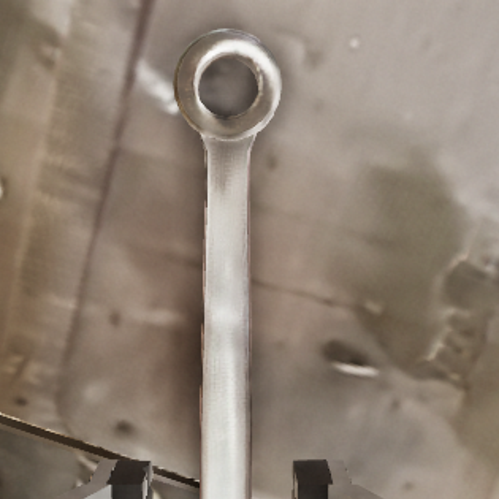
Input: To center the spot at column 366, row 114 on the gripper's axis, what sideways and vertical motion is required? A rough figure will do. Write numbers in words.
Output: right by two inches, up by four inches
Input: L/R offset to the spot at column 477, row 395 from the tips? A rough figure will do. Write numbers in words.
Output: right by three inches
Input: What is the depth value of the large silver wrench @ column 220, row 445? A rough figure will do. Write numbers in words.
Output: eight inches
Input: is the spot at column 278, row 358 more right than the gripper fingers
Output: yes
